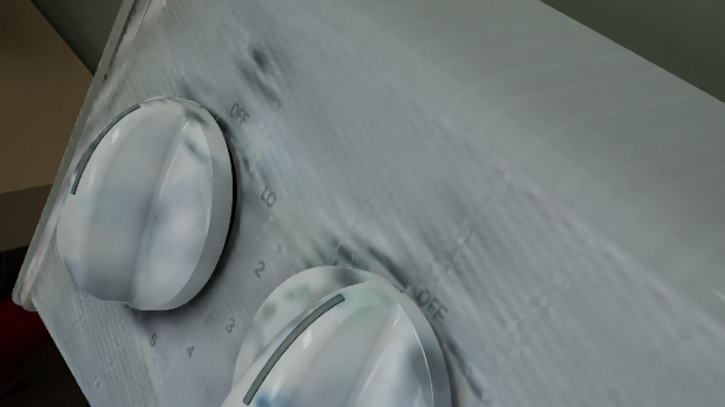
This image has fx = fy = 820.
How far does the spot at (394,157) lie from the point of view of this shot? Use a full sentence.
Seen from the camera, the spot at (394,157) lies at a depth of 16.0 cm.
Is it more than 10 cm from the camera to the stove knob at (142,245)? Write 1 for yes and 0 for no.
1
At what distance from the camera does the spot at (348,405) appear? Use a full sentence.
The distance between the lens and the spot at (348,405) is 14.3 cm.
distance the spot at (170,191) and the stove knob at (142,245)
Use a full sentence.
Measured in 3D, the distance from the spot at (170,191) to the stove knob at (142,245) is 1.6 cm.
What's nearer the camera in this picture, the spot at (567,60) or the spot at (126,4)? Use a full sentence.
The nearer to the camera, of the spot at (567,60) and the spot at (126,4), is the spot at (567,60).
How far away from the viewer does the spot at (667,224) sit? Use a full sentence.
The photo places the spot at (667,224) at a depth of 12.5 cm.
